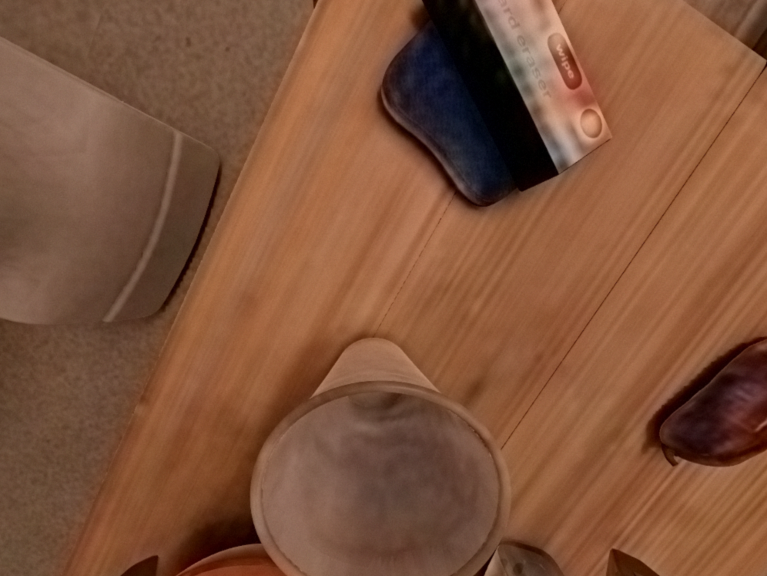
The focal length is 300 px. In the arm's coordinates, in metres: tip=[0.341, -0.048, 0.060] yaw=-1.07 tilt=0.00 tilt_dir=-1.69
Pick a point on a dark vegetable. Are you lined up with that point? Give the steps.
Dark vegetable: at (755, 388)
Where the gripper would land: (374, 381)
Offset right in the picture ~ 0.279 m
Offset up in the picture ~ 0.007 m, ignoring height (the point only appears below the landing spot because of the viewpoint)
Picture right, in the arm's axes = (cos(yaw), sin(yaw)) = (cos(-1.07), sin(-1.07)) = (0.480, -0.877)
Picture up, in the arm's axes = (-sin(yaw), cos(yaw)) = (0.877, 0.480)
Move = offset right * picture right + offset up * picture up = 0.279 * (0.480, -0.877) + 0.007 * (0.877, 0.480) = (0.140, -0.241) m
New position = tip + move = (0.341, -0.048) + (0.140, -0.241) = (0.481, -0.289) m
Length of the move = sqrt(0.140**2 + (-0.241)**2) = 0.279 m
Lined up (within 0.02 m)? 0.279 >= 0.02, so no
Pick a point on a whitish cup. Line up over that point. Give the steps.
Whitish cup: at (369, 523)
Where the gripper would land: (374, 381)
Offset right in the picture ~ -0.005 m
Offset up in the picture ~ -0.037 m
Picture right, in the arm's axes = (cos(yaw), sin(yaw)) = (cos(-1.07), sin(-1.07)) = (0.480, -0.877)
Picture up, in the arm's axes = (-sin(yaw), cos(yaw)) = (0.877, 0.480)
Move = offset right * picture right + offset up * picture up = -0.005 * (0.480, -0.877) + (-0.037) * (0.877, 0.480) = (-0.035, -0.013) m
New position = tip + move = (0.341, -0.048) + (-0.035, -0.013) = (0.306, -0.061) m
Length of the move = sqrt((-0.035)**2 + (-0.013)**2) = 0.037 m
Already lined up (within 0.02 m)? 0.037 >= 0.02, so no
